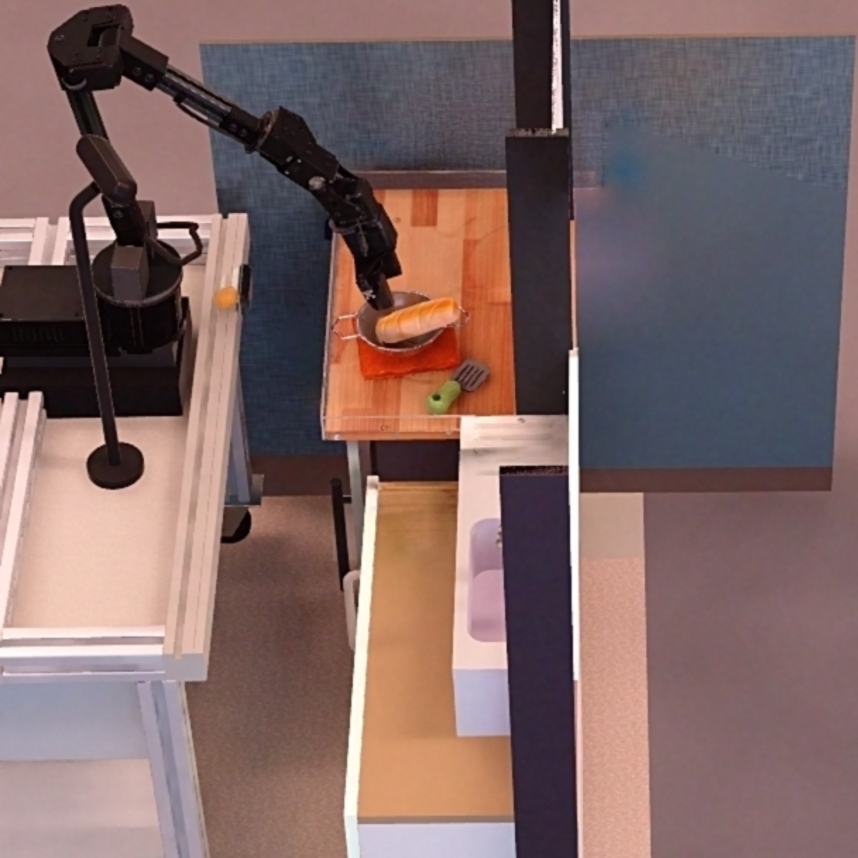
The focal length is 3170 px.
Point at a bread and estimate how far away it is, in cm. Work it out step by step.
Location: (393, 325)
Endpoints: (376, 333), (458, 306)
Apparent span = sqrt((458 - 376)^2 + (333 - 306)^2) = 86 px
Real span ≈ 9.5 cm
Distance = focal length * real span / apparent span = 3170 * 9.5 / 86 = 350.2 cm
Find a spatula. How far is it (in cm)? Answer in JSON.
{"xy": [436, 402], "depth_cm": 328.9}
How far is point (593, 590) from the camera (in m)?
3.812
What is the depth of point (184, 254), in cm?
355.5
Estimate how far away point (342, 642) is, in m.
3.759
